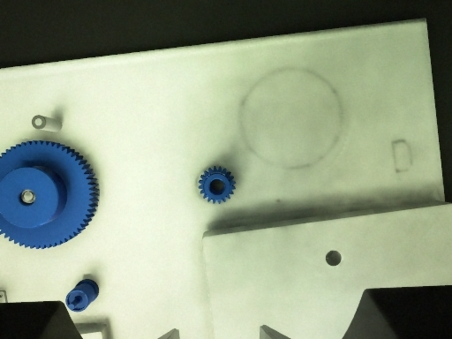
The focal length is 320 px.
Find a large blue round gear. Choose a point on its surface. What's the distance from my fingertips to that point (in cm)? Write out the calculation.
Where the fingertips would meet: at (219, 334), depth ≈ 14.8 cm
Large blue round gear: at (62, 174), depth ≈ 18.3 cm
Ahead = object depth − fingertip depth = 18.3 − 14.8 = 3.5 cm
Right of the fingertips ≈ -9.0 cm
Down from the fingertips ≈ -7.4 cm
Total distance = √(ahead² + right² + down²) = √(3.5² + (-9.0)² + (-7.4)²) = 12.2 cm
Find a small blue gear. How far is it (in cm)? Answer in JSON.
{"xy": [218, 195], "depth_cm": 17.5}
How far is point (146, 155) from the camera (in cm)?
19.4
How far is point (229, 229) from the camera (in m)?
0.193
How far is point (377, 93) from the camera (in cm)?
19.6
